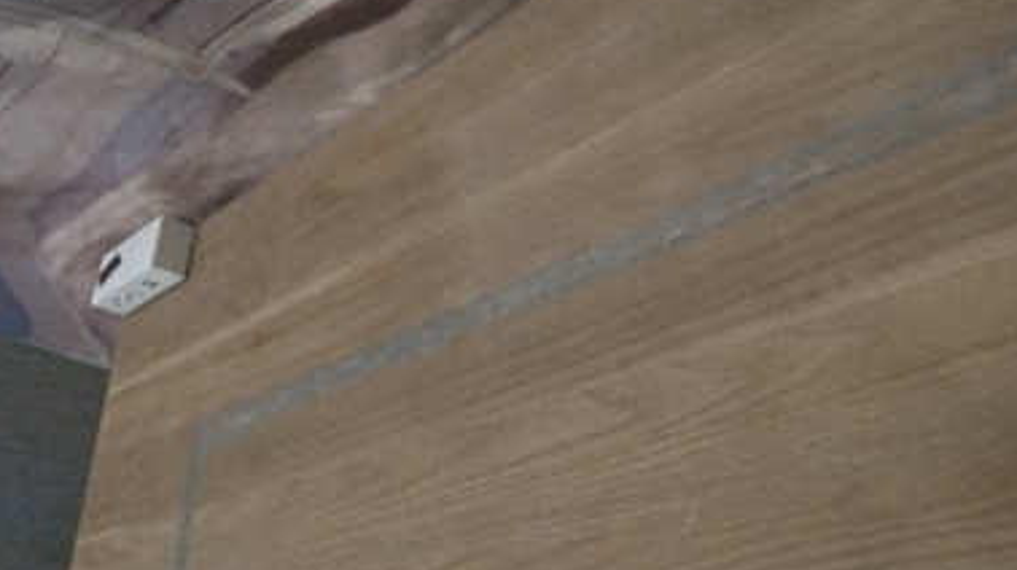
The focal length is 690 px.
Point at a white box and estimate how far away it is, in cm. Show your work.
Position in the image: (149, 272)
Edge pixels: (91, 306), (193, 233)
Span in the image = sqrt((193 - 91)^2 + (306 - 233)^2) = 125 px
Actual span: about 15.7 cm
Distance = focal length * actual span / span in the image = 690 * 15.7 / 125 = 86.7 cm
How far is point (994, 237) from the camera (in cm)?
32.2
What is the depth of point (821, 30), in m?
0.42
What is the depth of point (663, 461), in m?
0.38
